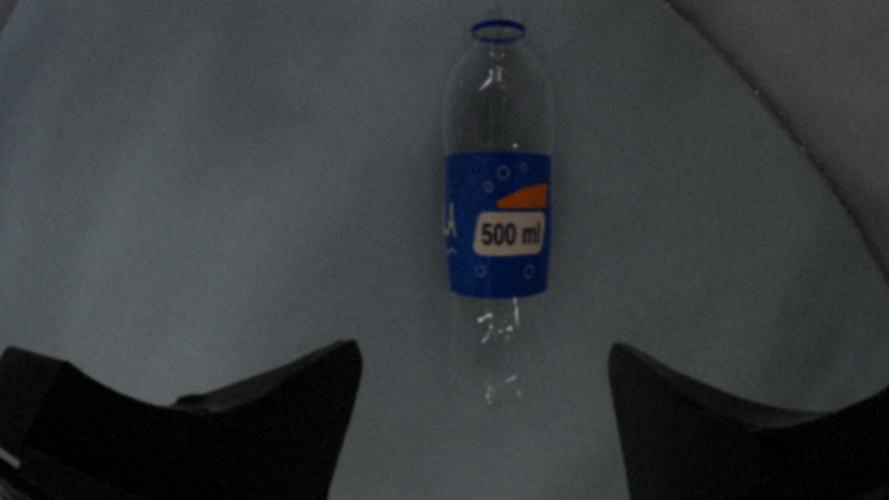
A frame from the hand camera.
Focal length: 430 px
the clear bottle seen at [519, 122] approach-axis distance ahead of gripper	11 cm.
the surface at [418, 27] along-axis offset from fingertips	19 cm.
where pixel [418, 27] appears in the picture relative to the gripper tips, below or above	Above.
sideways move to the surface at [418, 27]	Left by 4 cm.
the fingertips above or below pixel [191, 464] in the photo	Above.
